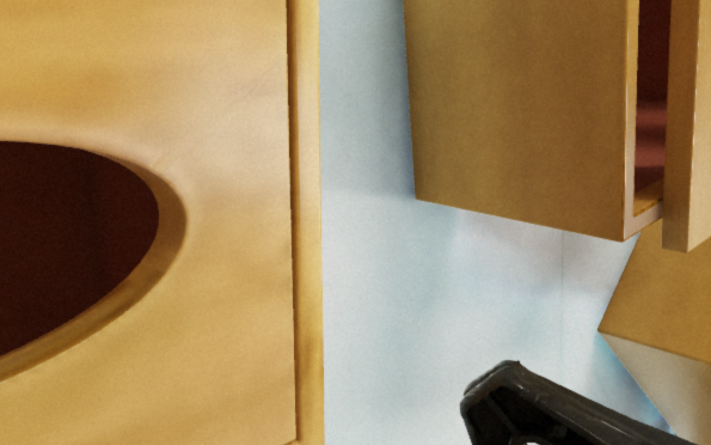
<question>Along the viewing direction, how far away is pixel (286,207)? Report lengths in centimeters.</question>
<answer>about 16.7 centimeters</answer>
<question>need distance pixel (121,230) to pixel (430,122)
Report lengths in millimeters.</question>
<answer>about 131 millimeters</answer>
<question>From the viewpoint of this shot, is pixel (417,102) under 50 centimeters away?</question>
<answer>yes</answer>
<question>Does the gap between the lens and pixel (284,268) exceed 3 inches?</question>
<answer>yes</answer>
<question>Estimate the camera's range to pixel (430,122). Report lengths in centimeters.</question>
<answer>about 30.9 centimeters</answer>
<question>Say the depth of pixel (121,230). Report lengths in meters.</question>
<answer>about 0.217 meters</answer>
